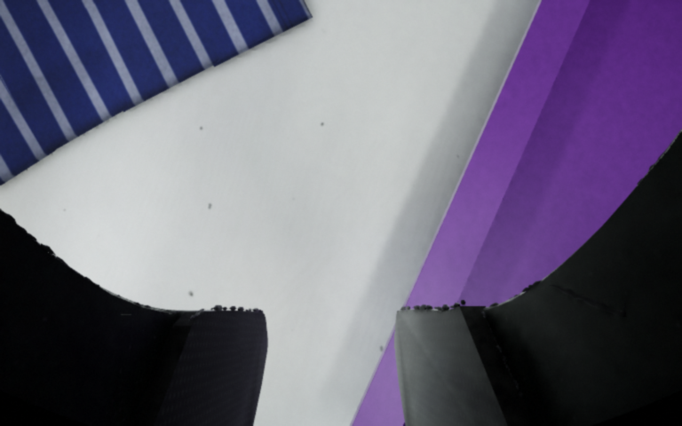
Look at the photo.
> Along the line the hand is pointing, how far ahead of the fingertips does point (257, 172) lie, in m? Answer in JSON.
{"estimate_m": 0.177}
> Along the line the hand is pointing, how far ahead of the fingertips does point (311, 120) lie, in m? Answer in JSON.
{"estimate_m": 0.196}
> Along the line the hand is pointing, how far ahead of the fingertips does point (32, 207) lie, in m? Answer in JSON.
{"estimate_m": 0.169}
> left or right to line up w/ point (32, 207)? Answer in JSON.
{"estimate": "left"}
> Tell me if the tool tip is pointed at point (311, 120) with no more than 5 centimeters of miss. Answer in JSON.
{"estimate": true}
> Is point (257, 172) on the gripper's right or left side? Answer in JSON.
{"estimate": "left"}
